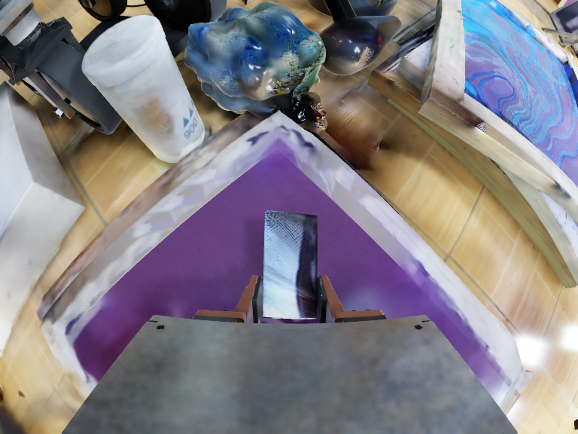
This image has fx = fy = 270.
<question>Can you tell how far pixel column 323, row 99 is from the camera?</question>
<answer>0.40 metres</answer>
<question>delta depth the white container at column 155, row 94 vs the card at column 296, row 299?</question>
<answer>0.03 metres</answer>
<question>Quick one: depth of pixel column 457, row 401?</question>
<answer>0.06 metres</answer>
<question>What depth would a depth sensor at the camera report for pixel column 181, row 273?</question>
<answer>0.28 metres</answer>
<question>Are the camera and pixel column 270, row 102 separated by more than 0.19 metres?</question>
<answer>yes</answer>
